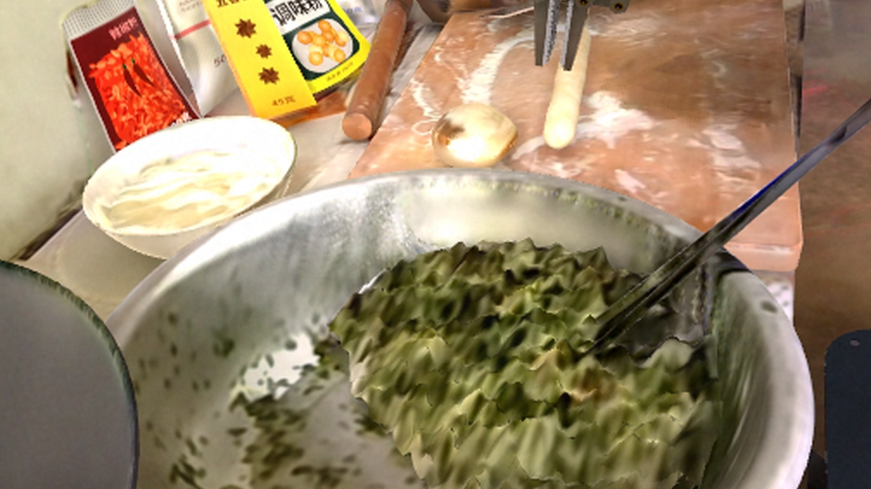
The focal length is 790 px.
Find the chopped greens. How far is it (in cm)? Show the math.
Location: (593, 450)
Edge pixels: (382, 430), (701, 329)
Span in pixels = sqrt((701 - 382)**2 + (430 - 329)**2) = 335 px
Real span ~ 17.7 cm
Depth = focal length * real span / span in pixels = 790 * 17.7 / 335 = 41.7 cm
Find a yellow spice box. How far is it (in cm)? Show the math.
Location: (275, 90)
Edge pixels: (226, 59), (279, 33)
Span in pixels = sqrt((279 - 226)**2 + (59 - 33)**2) = 59 px
Real span ~ 5.9 cm
Depth = focal length * real span / span in pixels = 790 * 5.9 / 59 = 79.0 cm
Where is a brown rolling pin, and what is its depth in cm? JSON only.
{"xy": [403, 2], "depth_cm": 92.8}
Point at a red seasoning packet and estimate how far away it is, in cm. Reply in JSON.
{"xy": [132, 69], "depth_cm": 76.7}
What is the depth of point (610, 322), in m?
0.431
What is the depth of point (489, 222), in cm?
51.5
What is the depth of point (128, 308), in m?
0.450
